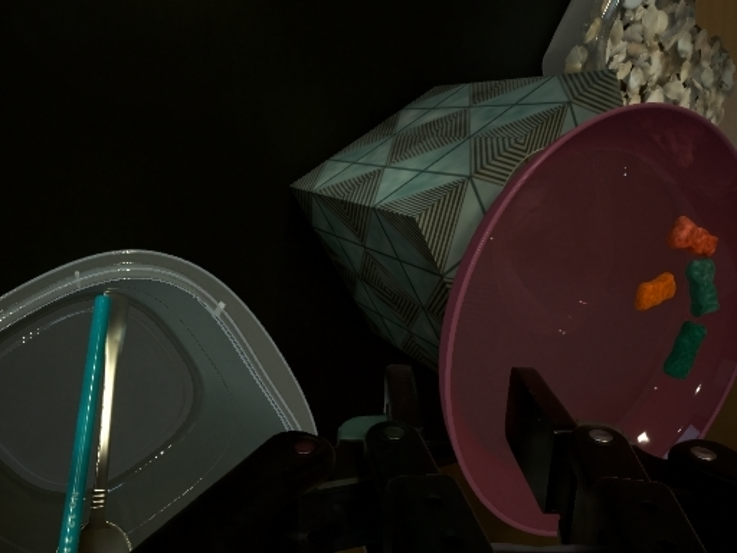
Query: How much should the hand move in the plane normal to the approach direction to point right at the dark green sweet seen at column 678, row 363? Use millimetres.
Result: Right 133mm / down 40mm.
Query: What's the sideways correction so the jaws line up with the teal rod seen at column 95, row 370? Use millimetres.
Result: Left 147mm.
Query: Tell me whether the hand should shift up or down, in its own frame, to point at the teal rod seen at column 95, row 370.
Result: Down.
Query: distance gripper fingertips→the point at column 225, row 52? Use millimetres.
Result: 216mm.
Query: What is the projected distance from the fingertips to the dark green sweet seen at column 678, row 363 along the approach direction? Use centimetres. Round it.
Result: 12cm.
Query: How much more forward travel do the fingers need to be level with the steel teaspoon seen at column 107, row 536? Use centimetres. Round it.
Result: 8cm.
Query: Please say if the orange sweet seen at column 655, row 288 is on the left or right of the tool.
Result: Right.
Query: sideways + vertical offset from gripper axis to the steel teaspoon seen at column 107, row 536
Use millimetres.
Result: Left 140mm / down 102mm.
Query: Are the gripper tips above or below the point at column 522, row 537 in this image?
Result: Above.
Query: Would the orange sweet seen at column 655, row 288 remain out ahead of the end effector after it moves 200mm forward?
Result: No.
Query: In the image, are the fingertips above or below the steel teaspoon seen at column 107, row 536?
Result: Above.
